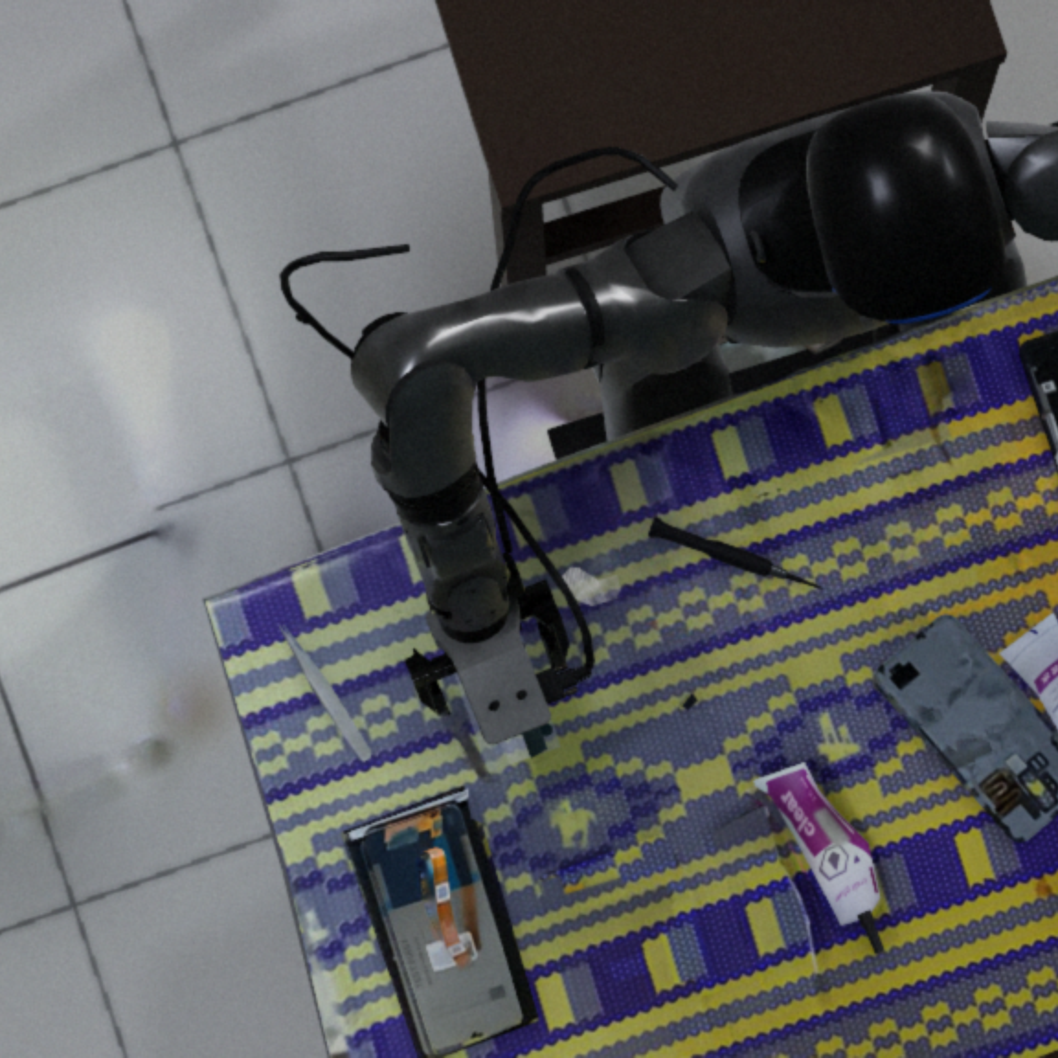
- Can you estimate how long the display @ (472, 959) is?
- 0.16 m
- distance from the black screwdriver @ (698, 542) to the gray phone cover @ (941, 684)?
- 0.20 m
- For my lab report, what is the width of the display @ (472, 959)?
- 0.07 m
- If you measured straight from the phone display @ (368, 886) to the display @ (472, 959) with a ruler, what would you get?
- 0.09 m
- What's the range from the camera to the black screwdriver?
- 3.45 m
